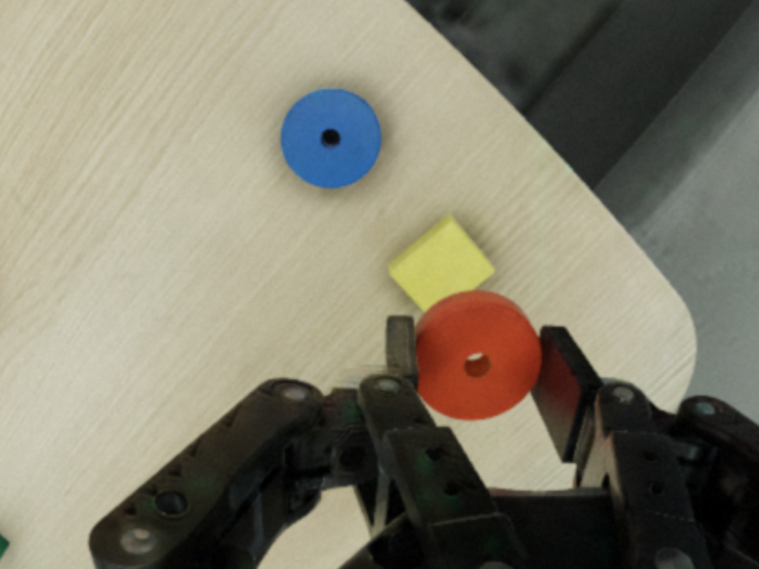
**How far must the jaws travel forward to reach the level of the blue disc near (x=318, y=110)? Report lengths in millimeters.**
Approx. 69 millimeters.

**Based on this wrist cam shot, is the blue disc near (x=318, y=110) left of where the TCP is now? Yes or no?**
Yes.

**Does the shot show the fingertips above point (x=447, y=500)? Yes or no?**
Yes.

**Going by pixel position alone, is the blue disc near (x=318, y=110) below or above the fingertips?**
Above.

